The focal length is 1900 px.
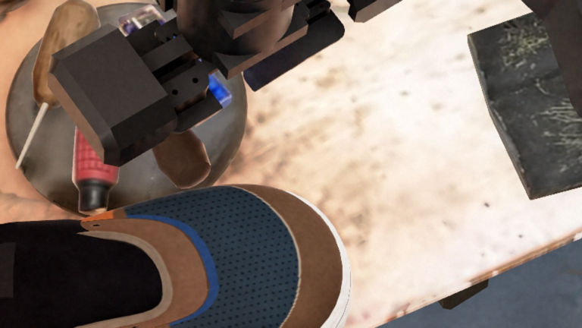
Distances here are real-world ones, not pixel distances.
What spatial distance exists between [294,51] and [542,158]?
6.35 inches

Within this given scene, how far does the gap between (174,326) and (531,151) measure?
235 mm

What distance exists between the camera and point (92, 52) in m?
0.921

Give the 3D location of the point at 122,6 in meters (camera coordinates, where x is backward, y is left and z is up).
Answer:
(-1.098, 0.098, 0.091)

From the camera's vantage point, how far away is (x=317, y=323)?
96.9cm

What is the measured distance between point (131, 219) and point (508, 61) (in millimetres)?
245

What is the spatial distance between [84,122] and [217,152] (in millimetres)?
149

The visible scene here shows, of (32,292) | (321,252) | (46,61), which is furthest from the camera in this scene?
(46,61)

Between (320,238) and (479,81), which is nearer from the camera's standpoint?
(320,238)

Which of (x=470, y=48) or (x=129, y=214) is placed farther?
(x=470, y=48)

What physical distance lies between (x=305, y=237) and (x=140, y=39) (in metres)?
0.132

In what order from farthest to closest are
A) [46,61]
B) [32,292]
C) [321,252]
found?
[46,61] → [321,252] → [32,292]

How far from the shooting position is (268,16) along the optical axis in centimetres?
89.5

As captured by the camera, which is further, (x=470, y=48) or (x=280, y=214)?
(x=470, y=48)

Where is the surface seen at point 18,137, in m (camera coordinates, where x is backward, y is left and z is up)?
(-1.063, 0.153, 0.015)

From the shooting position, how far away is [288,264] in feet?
3.163

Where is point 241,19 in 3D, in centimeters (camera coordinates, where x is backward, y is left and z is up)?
(-88.5, 2.3, 6.7)

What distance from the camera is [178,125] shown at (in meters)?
0.943

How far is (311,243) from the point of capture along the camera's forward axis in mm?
976

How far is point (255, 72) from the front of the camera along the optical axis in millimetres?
1017

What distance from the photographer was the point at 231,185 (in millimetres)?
990

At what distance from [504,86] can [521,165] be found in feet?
0.164

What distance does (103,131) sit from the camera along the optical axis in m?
0.906
